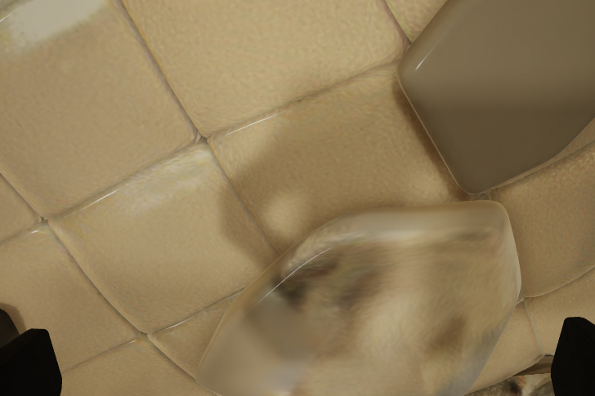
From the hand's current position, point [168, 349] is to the left.
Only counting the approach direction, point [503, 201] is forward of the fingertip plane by 4.6 centimetres.
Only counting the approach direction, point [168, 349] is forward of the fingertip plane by 4.5 centimetres.
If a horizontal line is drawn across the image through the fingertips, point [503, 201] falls above it.
